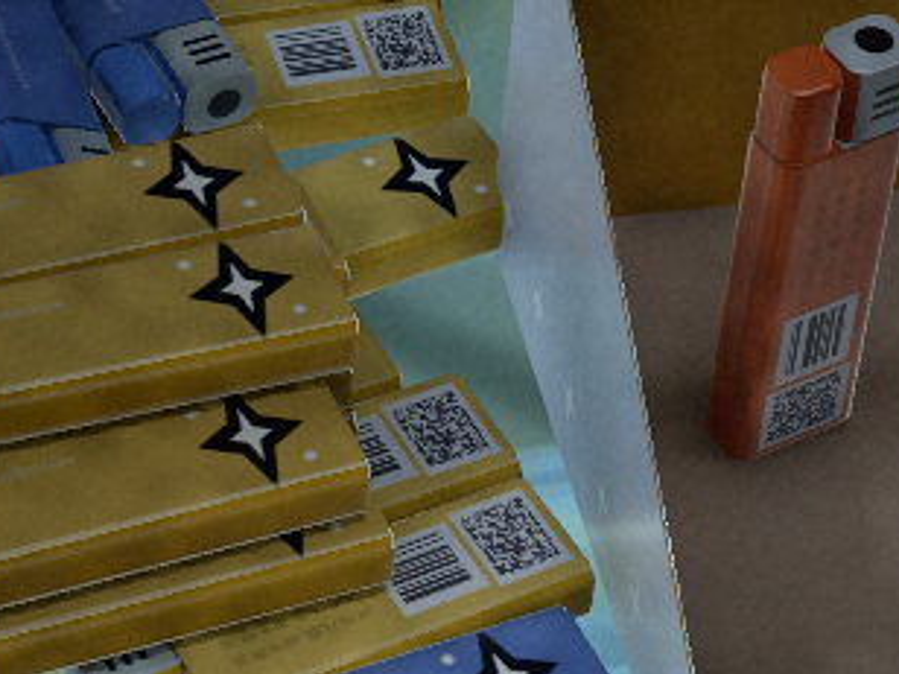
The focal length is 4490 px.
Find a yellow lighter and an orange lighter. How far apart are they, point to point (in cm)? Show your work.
Yellow lighter: pixel (170, 599), depth ≈ 67.8 cm
Orange lighter: pixel (839, 214), depth ≈ 70.7 cm
Gap in the image plane ≈ 11.8 cm
Depth gap = 70.7 − 67.8 = 2.9 cm
Distance = √(gap in the image plane² + depth gap²) = √(11.8² + 2.9²) = 12.2 cm
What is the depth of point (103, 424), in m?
0.684
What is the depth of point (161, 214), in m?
0.716
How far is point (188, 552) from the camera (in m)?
0.679
